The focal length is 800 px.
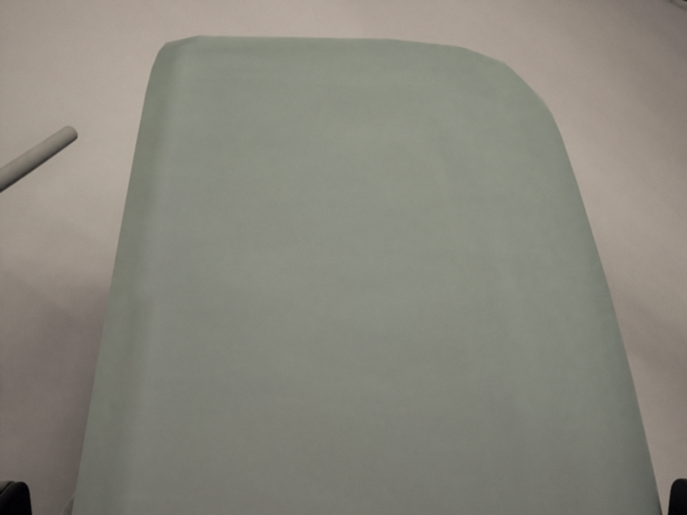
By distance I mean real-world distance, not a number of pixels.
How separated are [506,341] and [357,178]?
0.03m

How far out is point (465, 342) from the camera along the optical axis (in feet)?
0.35

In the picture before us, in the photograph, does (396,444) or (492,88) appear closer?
(396,444)

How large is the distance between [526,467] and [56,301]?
5.83 inches

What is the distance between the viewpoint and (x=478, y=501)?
3.80 inches

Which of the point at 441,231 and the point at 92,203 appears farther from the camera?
the point at 92,203

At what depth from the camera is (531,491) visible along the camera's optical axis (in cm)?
9.7

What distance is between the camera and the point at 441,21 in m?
0.49

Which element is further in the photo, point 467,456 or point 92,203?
point 92,203

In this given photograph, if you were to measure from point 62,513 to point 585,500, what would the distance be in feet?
0.25

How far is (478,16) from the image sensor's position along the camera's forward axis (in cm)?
53.5

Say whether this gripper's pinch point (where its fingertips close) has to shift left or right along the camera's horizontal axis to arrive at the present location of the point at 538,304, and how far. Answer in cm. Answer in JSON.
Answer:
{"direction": "right", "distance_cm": 2.6}

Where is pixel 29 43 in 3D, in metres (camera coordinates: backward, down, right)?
(-0.270, -0.072, -0.105)

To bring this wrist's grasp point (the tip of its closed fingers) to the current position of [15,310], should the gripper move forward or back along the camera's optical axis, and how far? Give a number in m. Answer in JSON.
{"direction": "forward", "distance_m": 0.080}

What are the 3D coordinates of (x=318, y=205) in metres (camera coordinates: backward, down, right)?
(-0.120, -0.008, -0.004)

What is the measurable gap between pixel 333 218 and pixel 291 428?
0.03m

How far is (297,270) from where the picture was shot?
11.4 centimetres

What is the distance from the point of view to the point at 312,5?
408 millimetres

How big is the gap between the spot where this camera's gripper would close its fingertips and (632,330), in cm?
28.3

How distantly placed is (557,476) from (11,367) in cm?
14.0

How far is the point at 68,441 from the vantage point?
0.19m

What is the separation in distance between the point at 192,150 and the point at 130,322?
0.101 ft

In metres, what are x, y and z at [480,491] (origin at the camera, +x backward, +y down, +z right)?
(-0.097, 0.028, 0.017)

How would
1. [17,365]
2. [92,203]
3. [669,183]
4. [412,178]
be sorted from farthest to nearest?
[669,183]
[92,203]
[17,365]
[412,178]

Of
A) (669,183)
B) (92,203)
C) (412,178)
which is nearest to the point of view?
(412,178)

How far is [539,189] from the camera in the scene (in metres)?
0.12

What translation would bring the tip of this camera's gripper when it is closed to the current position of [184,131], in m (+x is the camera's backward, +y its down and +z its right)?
(-0.006, -0.055, -0.026)
